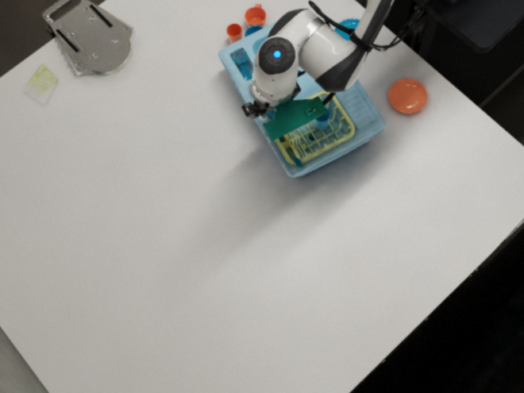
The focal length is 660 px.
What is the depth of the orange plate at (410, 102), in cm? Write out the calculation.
Physical span ≈ 9.9 cm
Opposite edges: (388, 96), (426, 96)
Span in the image = 426 − 388 = 38 px
Depth = focal length × physical span ÷ span in the image = 660 × 9.9 ÷ 38 = 171.9 cm
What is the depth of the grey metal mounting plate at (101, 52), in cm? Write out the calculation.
Physical span ≈ 16.6 cm
Opposite edges: (65, 52), (116, 17)
Span in the image = √((116 − 65)² + (52 − 17)²) = 62 px
Depth = focal length × physical span ÷ span in the image = 660 × 16.6 ÷ 62 = 176.7 cm
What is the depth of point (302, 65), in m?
1.269
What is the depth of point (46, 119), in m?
1.697
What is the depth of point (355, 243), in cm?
156.6
